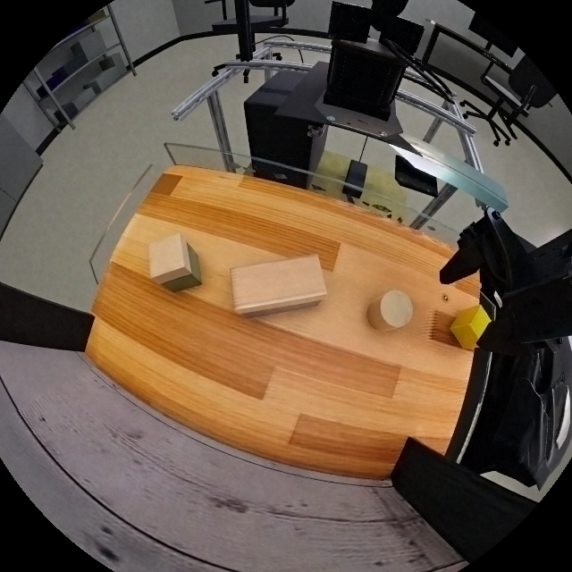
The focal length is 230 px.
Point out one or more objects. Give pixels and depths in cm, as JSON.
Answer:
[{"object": "wooden cylinder", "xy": [396, 302], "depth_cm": 15.8}, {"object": "natural wood block", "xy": [252, 291], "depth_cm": 14.5}]

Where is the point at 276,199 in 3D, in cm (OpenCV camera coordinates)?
(-0.9, -8.6, 21.7)

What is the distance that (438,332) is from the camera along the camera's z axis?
182 mm

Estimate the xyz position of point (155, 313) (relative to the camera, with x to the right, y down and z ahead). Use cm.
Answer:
(-11.7, 2.5, 18.4)

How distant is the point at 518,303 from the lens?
0.06 m

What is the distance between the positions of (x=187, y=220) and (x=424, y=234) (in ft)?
0.81

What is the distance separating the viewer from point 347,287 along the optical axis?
0.19 meters

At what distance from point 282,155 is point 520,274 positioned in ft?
1.80

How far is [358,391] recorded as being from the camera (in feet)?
0.55

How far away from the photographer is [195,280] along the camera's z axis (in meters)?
0.18

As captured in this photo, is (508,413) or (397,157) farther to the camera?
(397,157)

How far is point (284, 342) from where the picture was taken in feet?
0.59

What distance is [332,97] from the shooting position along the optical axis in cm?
21.5

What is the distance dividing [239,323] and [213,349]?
3.1 centimetres

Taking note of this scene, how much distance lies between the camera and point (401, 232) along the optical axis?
0.21 meters

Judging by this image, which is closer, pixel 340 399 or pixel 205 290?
pixel 340 399

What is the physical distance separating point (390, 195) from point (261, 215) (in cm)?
63.0
